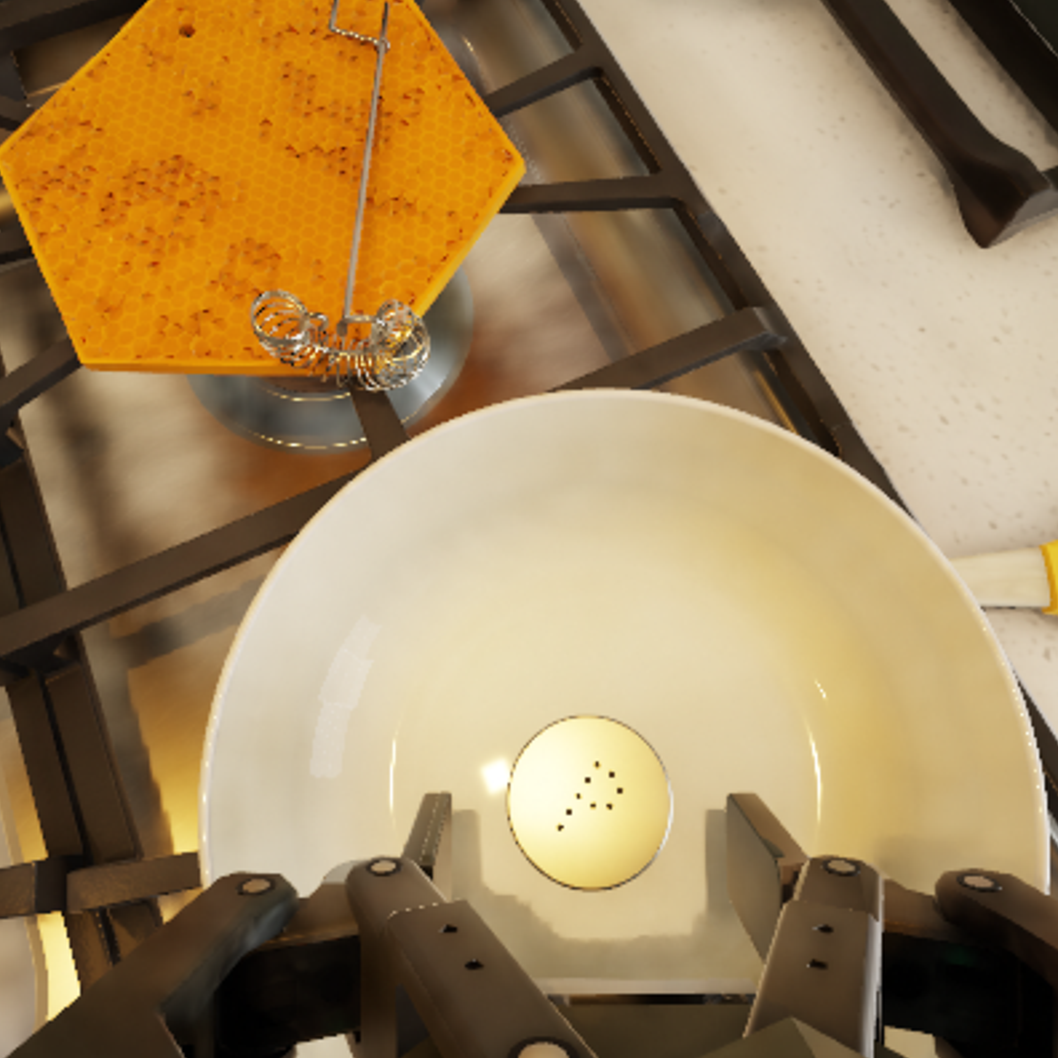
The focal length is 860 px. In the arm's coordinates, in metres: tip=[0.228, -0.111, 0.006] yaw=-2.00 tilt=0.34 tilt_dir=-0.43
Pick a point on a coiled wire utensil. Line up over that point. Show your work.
Coiled wire utensil: pixel (391, 335)
Spot straight below the gripper: (574, 827)
Error right in the picture ≈ -0.053 m
Error up in the picture ≈ 0.135 m
Picture right, in the arm's axes = (cos(yaw), sin(yaw)) = (cos(-2.00), sin(-2.00)) = (-0.416, -0.909)
Picture up, in the arm's axes = (-sin(yaw), cos(yaw)) = (0.909, -0.416)
Move = error right × picture right + error up × picture up = -0.053 × (-0.416, -0.909) + 0.135 × (0.909, -0.416) = (0.145, -0.008) m
Goal = tip + move = (0.228, -0.111) + (0.145, -0.008) = (0.373, -0.119) m
Length of the move = √(0.145² + (-0.008)²) = 0.145 m
Lined up to begin with (within 0.02 m)? 0.145 ≥ 0.02, so no
